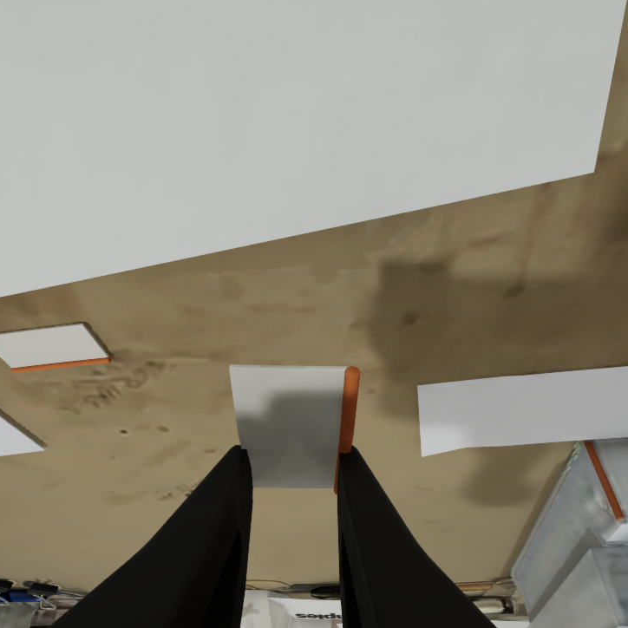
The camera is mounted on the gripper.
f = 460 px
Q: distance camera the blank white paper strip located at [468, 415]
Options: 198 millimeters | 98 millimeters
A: 198 millimeters
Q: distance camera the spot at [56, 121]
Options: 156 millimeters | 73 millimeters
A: 73 millimeters
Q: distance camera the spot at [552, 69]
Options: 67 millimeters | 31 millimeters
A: 67 millimeters
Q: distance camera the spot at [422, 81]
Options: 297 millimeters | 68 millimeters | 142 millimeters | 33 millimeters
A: 68 millimeters
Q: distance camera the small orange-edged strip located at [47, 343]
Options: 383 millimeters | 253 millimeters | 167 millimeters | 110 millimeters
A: 167 millimeters
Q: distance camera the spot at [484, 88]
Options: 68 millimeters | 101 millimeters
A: 68 millimeters
